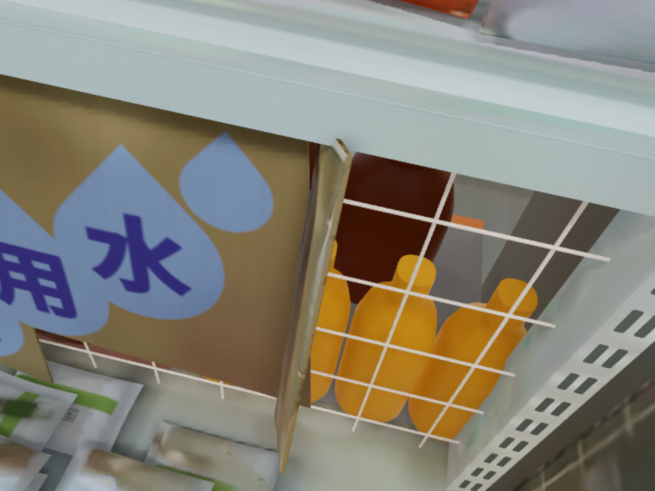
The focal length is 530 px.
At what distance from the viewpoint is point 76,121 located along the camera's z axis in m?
0.28

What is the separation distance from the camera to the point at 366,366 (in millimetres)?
442

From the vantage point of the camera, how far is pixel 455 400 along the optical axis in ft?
1.48

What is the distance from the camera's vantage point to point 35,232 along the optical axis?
1.132 feet

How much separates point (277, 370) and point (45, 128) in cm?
22.4

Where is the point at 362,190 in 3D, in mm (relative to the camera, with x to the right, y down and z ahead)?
(33, -51, 501)

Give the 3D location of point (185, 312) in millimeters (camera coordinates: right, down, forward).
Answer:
(-100, 47, 373)

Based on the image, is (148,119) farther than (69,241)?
No

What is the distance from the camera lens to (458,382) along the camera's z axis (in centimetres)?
43.0

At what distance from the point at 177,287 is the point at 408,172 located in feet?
0.80

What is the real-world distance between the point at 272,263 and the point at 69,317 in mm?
185

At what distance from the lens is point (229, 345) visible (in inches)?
15.31

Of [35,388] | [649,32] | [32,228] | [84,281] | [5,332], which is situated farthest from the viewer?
[35,388]

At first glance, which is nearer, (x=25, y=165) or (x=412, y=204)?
(x=25, y=165)

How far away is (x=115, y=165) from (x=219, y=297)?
0.11 meters

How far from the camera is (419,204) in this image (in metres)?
0.49

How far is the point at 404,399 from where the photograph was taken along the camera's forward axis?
0.49 meters
